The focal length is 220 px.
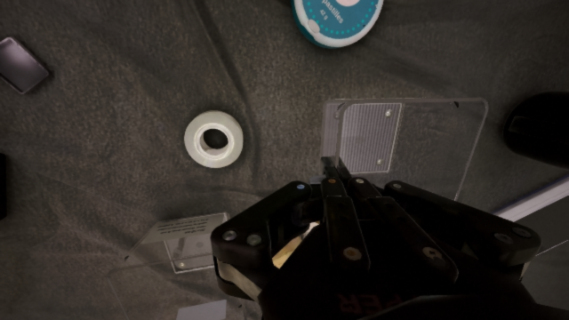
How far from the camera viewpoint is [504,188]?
32.1 centimetres

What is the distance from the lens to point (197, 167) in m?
0.236

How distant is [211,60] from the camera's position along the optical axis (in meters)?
0.200

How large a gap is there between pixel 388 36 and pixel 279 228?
0.216 m

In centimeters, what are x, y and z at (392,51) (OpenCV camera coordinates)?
(10.7, -10.8, 22.3)

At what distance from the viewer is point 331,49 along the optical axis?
0.217 m

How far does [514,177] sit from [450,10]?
0.254 metres

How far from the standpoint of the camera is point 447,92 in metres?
0.249

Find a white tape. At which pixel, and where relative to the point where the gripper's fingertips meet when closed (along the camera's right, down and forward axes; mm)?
(204, 154), offset (-110, -12, 43)

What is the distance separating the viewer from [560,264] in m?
0.415

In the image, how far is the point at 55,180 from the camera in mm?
215

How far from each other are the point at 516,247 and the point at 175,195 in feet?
0.838

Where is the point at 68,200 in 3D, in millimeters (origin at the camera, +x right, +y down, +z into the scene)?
(-215, 40, 224)

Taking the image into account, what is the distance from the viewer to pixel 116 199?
231mm

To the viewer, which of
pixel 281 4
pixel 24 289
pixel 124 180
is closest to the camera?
pixel 281 4

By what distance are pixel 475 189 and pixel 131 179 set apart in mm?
428

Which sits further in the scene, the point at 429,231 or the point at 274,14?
the point at 274,14

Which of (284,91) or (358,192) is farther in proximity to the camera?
(284,91)

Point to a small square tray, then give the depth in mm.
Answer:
(18,63), 179 mm
